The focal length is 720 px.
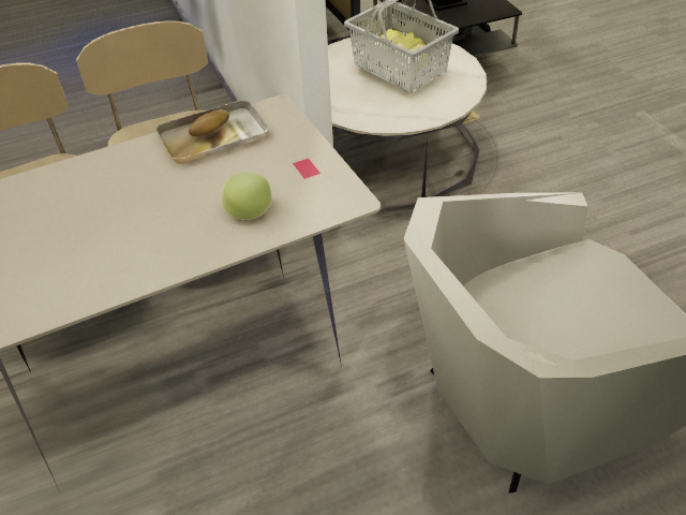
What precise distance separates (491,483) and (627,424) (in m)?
0.460

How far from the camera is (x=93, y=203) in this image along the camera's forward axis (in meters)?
1.949

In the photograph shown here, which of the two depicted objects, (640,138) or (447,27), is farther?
(640,138)

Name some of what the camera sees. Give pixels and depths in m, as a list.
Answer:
- wooden chair (121,53): 2.525 m
- grey basket (390,58): 2.865 m
- brown oval food (213,121): 2.125 m
- green round produce (244,188): 1.819 m
- metal tray (251,127): 2.171 m

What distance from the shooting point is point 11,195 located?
198.5cm

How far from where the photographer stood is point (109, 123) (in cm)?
353.4

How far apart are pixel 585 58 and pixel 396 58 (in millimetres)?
1465

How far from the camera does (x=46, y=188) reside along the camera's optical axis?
2.003m

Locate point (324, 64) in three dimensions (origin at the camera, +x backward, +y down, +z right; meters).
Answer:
(-2.422, -0.644, -0.063)

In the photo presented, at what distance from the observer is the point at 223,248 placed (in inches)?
71.11

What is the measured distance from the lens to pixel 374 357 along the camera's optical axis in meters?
2.467

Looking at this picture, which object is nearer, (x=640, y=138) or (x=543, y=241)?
(x=543, y=241)

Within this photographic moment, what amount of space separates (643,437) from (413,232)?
861mm

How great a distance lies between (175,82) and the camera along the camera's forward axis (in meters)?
3.788

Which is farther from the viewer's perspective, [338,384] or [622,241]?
[622,241]

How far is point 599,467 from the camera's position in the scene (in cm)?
215.0

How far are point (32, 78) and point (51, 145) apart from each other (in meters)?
1.092

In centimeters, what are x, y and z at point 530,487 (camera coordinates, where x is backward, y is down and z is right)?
(-211.3, 67.2, 54.6)
